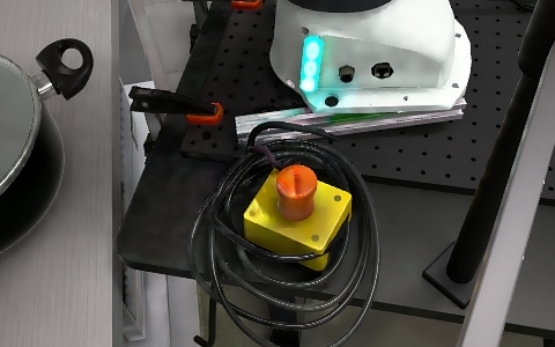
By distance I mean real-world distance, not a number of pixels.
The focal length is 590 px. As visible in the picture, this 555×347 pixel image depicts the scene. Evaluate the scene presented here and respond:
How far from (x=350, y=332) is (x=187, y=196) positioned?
0.232 meters

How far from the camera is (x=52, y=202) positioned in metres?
0.674

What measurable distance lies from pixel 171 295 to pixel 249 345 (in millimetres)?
235

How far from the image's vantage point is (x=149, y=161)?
66.8cm

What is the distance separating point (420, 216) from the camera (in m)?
0.606

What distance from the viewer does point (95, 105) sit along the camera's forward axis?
0.758 m

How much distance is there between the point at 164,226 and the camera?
0.616 metres

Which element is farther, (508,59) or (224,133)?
(508,59)

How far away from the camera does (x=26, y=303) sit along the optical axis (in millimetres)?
602

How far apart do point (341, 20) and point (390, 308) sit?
0.914ft

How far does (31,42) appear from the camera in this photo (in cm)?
83.6

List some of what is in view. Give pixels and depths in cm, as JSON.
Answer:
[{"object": "stop button", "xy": [286, 200], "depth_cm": 51.6}]

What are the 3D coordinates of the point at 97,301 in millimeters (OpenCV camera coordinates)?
(-184, 131, 599)

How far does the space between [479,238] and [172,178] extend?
0.331m

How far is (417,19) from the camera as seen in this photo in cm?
58.4

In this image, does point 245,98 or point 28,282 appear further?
point 245,98

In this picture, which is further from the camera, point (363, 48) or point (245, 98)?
point (245, 98)

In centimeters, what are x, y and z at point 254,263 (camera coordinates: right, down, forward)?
(-2.3, 8.9, 58.5)
